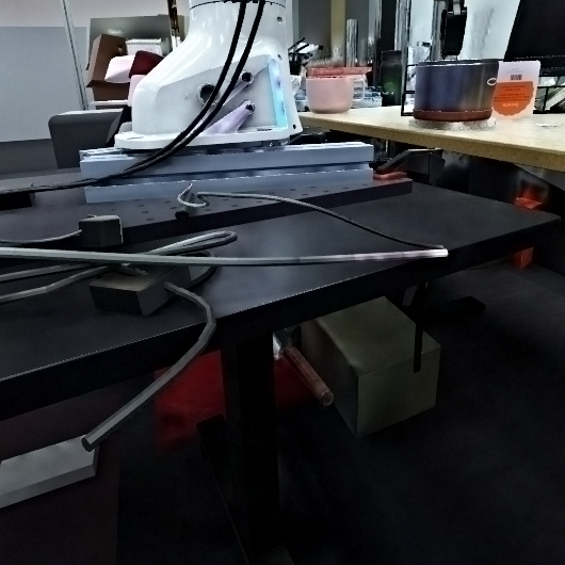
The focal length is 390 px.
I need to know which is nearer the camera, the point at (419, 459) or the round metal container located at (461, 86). the round metal container located at (461, 86)
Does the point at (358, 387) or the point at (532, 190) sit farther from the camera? the point at (532, 190)
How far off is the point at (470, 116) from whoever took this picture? approx. 20.7 in
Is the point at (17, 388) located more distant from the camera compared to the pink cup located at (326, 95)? no
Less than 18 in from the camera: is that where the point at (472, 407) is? no
